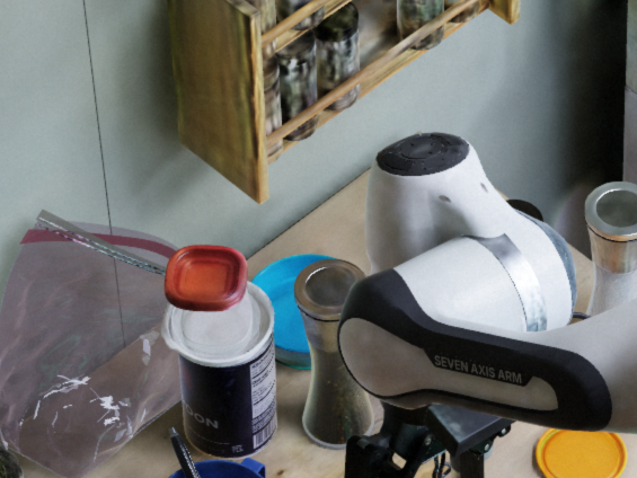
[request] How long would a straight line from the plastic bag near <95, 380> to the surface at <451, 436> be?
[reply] 0.6 m
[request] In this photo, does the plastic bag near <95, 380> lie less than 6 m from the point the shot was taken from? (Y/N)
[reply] Y
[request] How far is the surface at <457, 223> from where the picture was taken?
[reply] 2.6 m
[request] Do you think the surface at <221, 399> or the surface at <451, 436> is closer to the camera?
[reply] The surface at <451, 436>
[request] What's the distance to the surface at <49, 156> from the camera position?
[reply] 3.0 m
